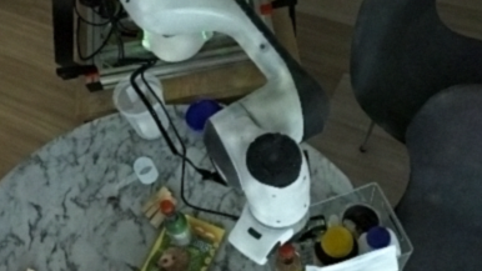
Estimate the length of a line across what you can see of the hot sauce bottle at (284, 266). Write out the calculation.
Physical span ≈ 4.9 cm
Edge pixels: (275, 266), (302, 266)
Apparent span = 302 - 275 = 27 px
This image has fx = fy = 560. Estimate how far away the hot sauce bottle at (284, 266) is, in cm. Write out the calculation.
Depth = focal length * physical span / apparent span = 560 * 4.9 / 27 = 101.6 cm
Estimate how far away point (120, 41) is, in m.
0.86
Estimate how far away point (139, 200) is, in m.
1.30
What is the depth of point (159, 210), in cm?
125.1
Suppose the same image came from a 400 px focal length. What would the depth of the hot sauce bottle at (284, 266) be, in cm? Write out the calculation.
Depth = focal length * physical span / apparent span = 400 * 4.9 / 27 = 72.6 cm
